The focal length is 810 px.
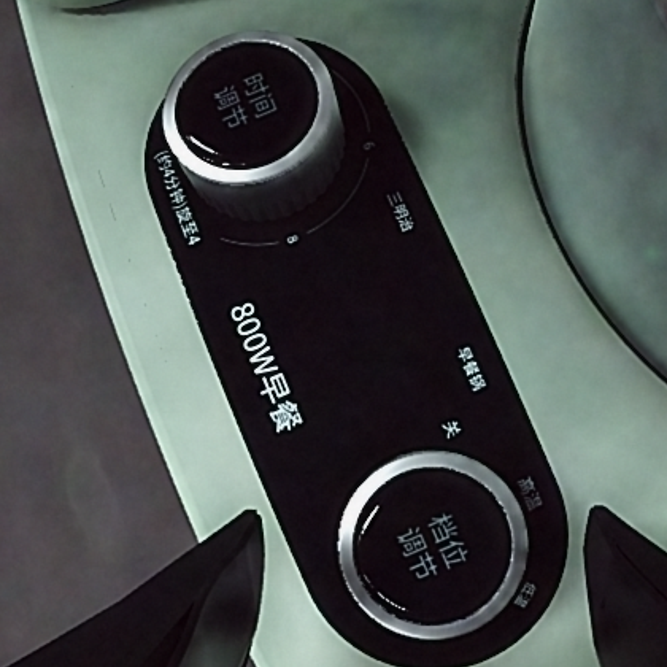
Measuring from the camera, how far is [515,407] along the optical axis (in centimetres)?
14.9

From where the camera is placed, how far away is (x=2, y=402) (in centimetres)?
21.8

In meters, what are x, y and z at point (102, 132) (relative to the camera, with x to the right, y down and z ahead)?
(-0.050, -0.044, 0.167)

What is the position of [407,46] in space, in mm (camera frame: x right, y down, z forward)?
(15, -61, 164)

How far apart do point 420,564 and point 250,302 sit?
2.41 inches

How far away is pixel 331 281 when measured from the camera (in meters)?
0.156

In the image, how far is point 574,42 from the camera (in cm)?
10.9

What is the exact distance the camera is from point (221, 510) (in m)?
0.151

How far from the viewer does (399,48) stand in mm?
164

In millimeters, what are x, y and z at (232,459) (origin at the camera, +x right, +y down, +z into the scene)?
(-20, 24, 153)

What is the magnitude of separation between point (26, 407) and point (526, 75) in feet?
0.517

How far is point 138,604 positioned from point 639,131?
87 millimetres

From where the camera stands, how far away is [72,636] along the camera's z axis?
84 mm

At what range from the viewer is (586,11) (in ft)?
0.325

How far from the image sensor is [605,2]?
0.091m
